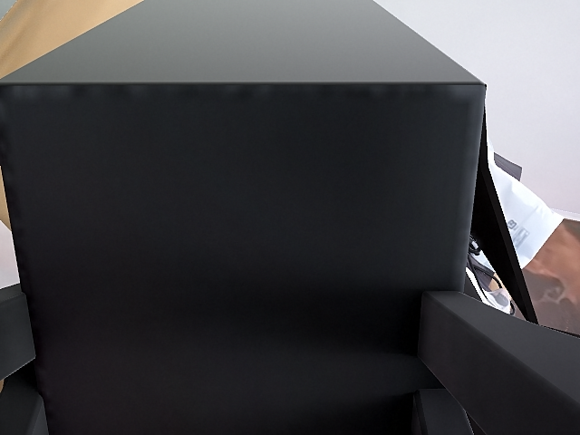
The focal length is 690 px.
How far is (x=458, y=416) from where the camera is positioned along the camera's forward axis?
0.095 metres

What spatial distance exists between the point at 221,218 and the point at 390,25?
61 millimetres

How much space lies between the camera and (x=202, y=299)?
0.092 meters

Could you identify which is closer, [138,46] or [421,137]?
[421,137]

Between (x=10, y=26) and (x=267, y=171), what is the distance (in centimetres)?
62.5

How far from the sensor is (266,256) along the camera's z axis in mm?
90

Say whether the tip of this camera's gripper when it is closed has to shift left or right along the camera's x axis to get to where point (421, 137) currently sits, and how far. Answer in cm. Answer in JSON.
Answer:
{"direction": "right", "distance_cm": 2.5}

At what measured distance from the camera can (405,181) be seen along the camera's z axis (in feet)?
0.283

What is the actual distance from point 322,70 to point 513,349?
0.141ft

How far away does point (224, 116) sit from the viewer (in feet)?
0.271

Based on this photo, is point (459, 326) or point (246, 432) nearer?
point (459, 326)

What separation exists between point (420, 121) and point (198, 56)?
0.034m

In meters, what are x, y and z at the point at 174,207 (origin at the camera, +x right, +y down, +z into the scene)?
(-0.014, -0.001, 0.087)

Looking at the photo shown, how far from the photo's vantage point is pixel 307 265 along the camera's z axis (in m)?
0.090

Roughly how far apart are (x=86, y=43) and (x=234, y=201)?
42mm

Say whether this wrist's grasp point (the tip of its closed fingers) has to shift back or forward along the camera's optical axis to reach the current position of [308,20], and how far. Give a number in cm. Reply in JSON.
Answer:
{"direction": "forward", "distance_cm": 2.4}

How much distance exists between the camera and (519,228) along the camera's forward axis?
77.3 cm

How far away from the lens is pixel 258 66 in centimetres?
9.1

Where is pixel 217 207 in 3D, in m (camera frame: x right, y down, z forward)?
(-0.009, -0.001, 0.087)

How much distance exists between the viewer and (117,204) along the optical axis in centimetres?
8.7

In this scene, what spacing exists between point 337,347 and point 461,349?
24 mm

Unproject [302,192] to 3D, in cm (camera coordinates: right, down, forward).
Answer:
(0.2, -0.3, 8.6)

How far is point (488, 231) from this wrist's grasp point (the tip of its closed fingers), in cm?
4.6

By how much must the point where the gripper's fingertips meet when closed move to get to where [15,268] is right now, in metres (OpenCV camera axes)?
(-0.202, 0.024, 0.420)
